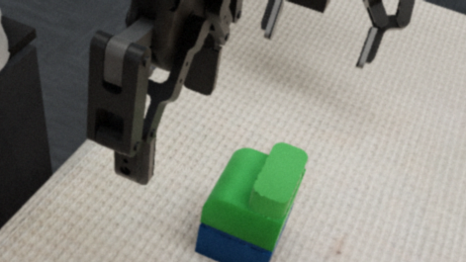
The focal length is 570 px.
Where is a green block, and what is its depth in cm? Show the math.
Location: (257, 209)
Endpoints: (235, 236), (273, 145)
Size in pixels = √((273 - 235)² + (236 - 145)²) = 99 px
Actual size ≈ 7.8 cm
Depth = focal length · actual size / size in pixels = 570 · 7.8 / 99 = 44.9 cm
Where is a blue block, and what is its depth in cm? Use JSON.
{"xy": [239, 256], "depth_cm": 47.3}
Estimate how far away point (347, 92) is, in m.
0.664
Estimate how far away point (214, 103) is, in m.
0.626
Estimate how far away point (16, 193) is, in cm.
75.0
